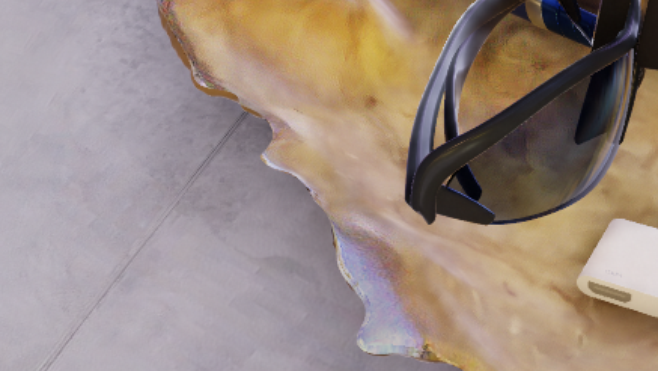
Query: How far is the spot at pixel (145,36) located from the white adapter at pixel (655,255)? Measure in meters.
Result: The actual distance between the spot at pixel (145,36) and the white adapter at pixel (655,255) is close to 0.213 m.
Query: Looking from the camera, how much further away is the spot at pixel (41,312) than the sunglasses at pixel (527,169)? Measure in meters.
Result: The spot at pixel (41,312) is more remote from the camera than the sunglasses at pixel (527,169) by 0.078 m.
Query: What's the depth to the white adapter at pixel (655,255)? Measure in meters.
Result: The estimated depth of the white adapter at pixel (655,255) from the camera is 0.341 m.
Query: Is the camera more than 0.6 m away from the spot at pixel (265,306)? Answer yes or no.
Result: No
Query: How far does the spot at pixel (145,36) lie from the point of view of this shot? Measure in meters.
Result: The picture puts the spot at pixel (145,36) at a depth of 0.447 m.
